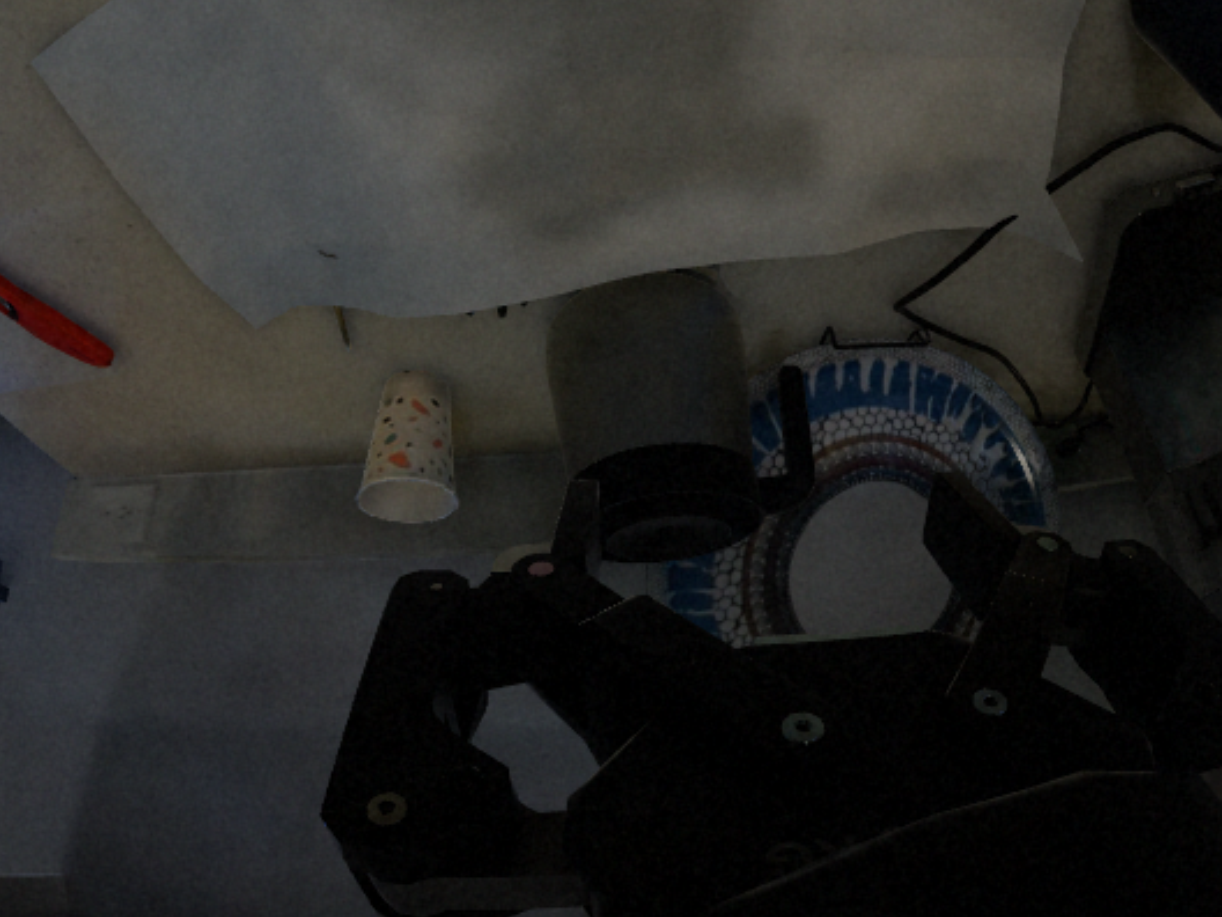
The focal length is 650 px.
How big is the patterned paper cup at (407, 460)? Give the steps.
Real size ≈ 13.1 cm
Edges: (407, 370), (407, 522)
Apparent size = 522 - 370 = 152 px
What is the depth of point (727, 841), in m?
0.06
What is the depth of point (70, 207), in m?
0.30
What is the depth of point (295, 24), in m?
0.25
